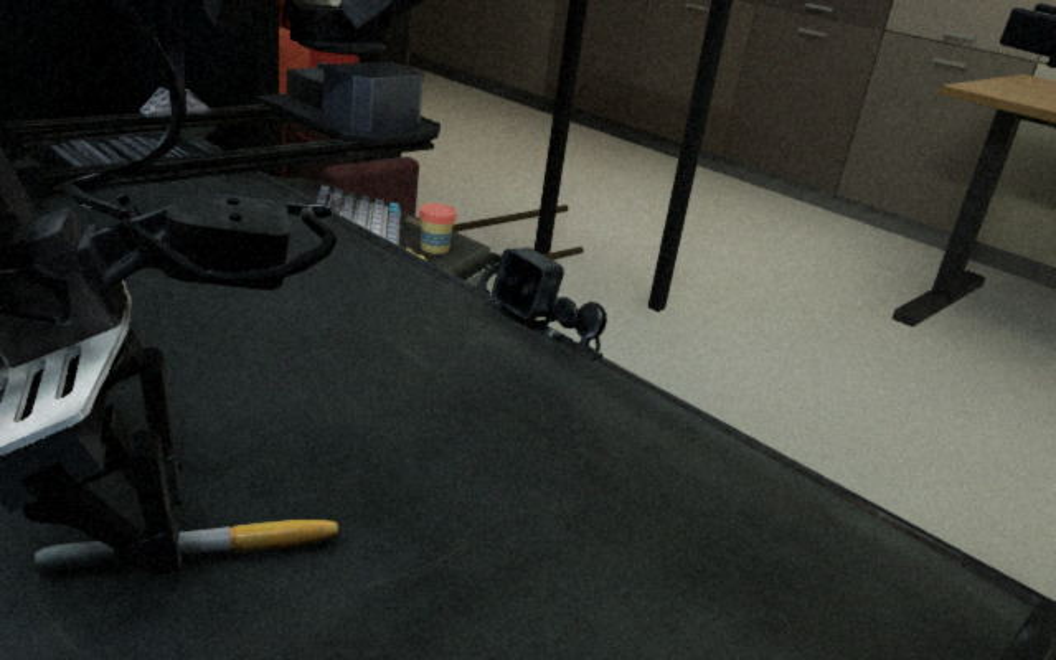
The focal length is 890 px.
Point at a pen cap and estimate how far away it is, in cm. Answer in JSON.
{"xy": [256, 537], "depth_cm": 44.0}
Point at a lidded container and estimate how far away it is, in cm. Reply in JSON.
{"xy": [439, 231], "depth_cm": 110.1}
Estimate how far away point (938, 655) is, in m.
0.44
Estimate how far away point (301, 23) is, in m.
1.00
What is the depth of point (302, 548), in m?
0.45
